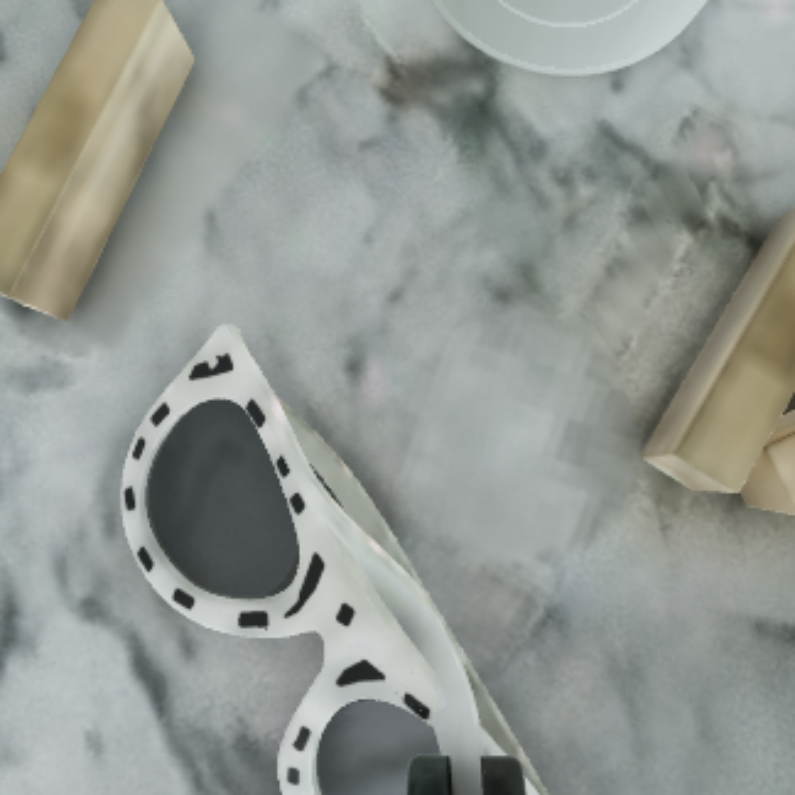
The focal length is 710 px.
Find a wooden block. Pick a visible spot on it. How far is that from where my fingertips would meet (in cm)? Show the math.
Where the fingertips would meet: pixel (462, 792), depth ≈ 11.9 cm
Wooden block: pixel (72, 123), depth ≈ 15.9 cm
Forward = object depth − fingertip depth = 15.9 − 11.9 = 4.0 cm
Right of the fingertips ≈ -8.5 cm
Down from the fingertips ≈ -12.4 cm
Straight-line distance = √(forward² + right² + down²) = √(4.0² + (-8.5)² + (-12.4)²) = 15.6 cm
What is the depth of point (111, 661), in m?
0.16
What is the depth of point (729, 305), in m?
0.18
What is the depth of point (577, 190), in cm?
18.4
